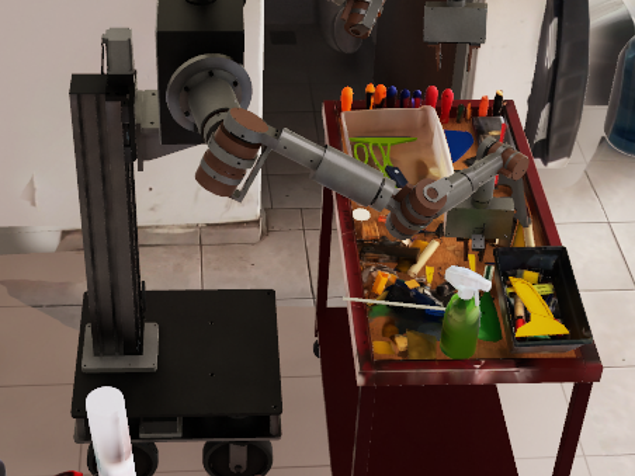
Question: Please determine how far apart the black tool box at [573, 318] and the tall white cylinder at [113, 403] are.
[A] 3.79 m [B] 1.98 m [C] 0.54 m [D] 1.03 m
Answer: D

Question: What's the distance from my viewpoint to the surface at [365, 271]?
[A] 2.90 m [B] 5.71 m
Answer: A

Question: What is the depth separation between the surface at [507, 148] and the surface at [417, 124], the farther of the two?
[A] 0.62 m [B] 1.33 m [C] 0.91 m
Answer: A

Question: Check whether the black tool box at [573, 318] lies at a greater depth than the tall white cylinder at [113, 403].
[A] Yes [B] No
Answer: A

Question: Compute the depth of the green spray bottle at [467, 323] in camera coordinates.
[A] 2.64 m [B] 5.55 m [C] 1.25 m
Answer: A

